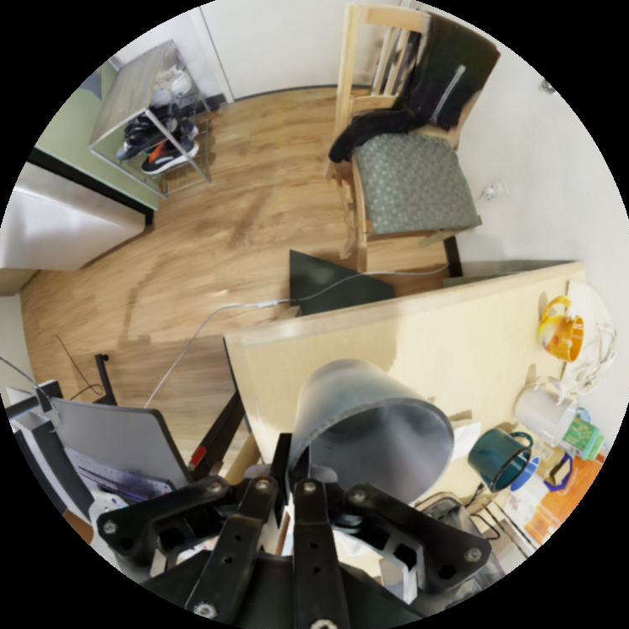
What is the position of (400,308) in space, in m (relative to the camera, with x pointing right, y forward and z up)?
(0.109, 0.270, 0.007)

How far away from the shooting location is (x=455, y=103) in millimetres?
374

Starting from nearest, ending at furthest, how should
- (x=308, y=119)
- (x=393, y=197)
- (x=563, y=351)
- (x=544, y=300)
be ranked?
(x=563, y=351) < (x=544, y=300) < (x=393, y=197) < (x=308, y=119)

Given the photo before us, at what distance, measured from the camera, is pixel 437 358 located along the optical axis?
0.913 feet

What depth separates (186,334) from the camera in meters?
1.030

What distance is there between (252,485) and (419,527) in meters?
0.062

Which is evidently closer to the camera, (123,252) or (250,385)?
(250,385)

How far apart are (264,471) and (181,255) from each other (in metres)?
1.188

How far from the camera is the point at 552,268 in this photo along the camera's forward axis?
0.284 meters

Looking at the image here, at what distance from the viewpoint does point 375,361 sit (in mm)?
275

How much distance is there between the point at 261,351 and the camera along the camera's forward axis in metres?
0.268

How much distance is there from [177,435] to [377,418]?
144.6cm

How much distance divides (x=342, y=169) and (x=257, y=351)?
108.7cm

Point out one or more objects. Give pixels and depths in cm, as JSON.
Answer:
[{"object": "orange mug", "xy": [555, 335], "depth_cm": 22.8}, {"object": "dark green mug", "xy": [503, 450], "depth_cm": 23.3}, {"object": "tall white mug", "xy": [544, 403], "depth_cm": 22.3}]

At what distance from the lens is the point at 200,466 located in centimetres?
44.7

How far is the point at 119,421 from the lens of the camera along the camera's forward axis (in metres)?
0.266

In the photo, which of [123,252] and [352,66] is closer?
[352,66]

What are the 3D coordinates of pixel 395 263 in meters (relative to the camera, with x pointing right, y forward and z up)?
(0.399, 1.037, 0.248)
